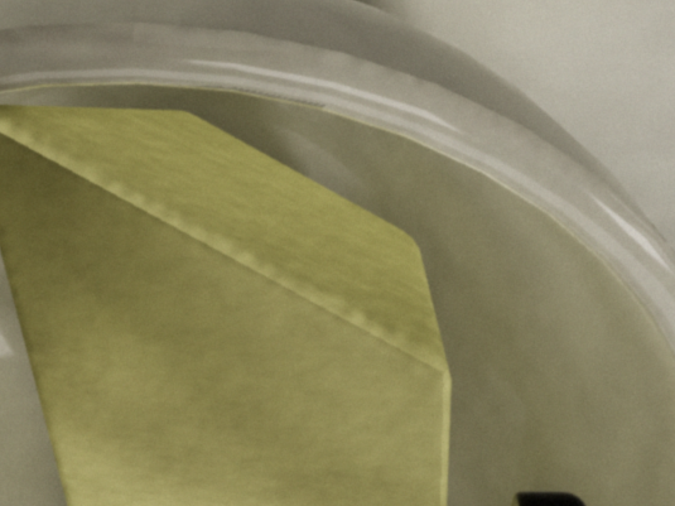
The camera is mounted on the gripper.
Is the spot at pixel x=179, y=406 or the spot at pixel x=472, y=186 the nearer one?
Options: the spot at pixel x=179, y=406 | the spot at pixel x=472, y=186
the spot at pixel x=179, y=406
Is the spot at pixel x=502, y=23 or the yellow sponge at pixel x=187, y=346 the nearer one?
Options: the spot at pixel x=502, y=23 | the yellow sponge at pixel x=187, y=346
the yellow sponge at pixel x=187, y=346
Is the spot at pixel x=649, y=52 or the spot at pixel x=245, y=287 the nearer one?
Options: the spot at pixel x=245, y=287 | the spot at pixel x=649, y=52
the spot at pixel x=245, y=287
I'm checking: the spot at pixel x=249, y=14 further than 20 cm from the camera?
Options: No | Yes
No
What distance separates the spot at pixel x=293, y=269 from the camera?
Options: 8.5 cm | 4.3 cm | 2.2 cm | 17.0 cm
8.5 cm
How far do you reckon the yellow sponge at pixel x=187, y=346 is from the spot at pixel x=502, y=23?
Options: 6.7 cm | 13.9 cm
6.7 cm
